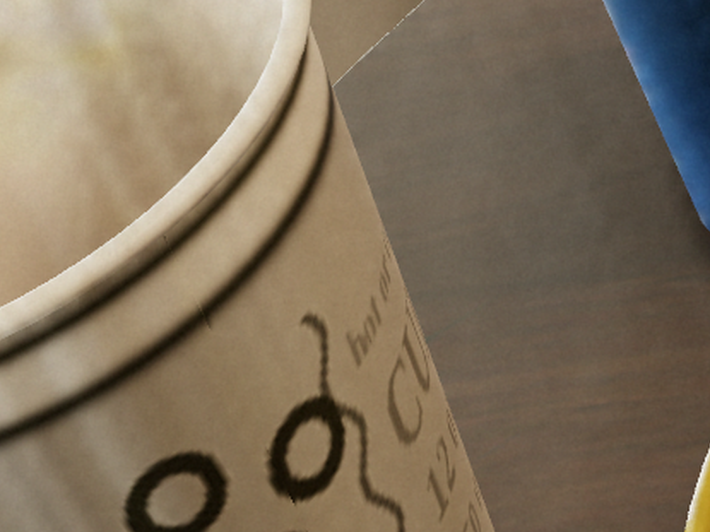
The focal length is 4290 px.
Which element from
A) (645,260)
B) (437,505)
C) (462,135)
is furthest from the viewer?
(462,135)

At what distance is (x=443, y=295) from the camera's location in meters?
0.628

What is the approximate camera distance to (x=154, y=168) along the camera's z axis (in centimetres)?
52.0

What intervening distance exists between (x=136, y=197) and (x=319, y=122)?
65mm

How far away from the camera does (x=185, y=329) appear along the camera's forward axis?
0.447 meters

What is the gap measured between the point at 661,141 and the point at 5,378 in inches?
8.45

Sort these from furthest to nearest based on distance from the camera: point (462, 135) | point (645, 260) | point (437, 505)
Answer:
point (462, 135)
point (645, 260)
point (437, 505)

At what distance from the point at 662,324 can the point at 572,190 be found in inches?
1.61

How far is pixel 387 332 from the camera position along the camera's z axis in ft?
1.562

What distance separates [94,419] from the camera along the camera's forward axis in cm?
44.6

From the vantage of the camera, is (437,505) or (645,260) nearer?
(437,505)

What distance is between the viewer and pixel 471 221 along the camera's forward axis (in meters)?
0.640

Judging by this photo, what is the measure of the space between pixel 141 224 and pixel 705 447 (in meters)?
0.158

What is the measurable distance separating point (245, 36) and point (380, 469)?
57mm

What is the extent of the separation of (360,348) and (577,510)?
4.48 inches

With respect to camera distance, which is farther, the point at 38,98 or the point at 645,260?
the point at 645,260

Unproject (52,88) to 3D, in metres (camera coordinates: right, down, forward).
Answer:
(-0.036, -0.021, 0.516)

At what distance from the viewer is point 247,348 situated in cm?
45.3

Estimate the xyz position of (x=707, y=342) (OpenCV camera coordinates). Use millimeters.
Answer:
(49, 11, 594)

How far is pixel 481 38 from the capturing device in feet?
2.226

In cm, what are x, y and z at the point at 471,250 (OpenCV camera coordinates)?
(1.7, -0.2, 63.4)

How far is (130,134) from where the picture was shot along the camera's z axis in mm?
518
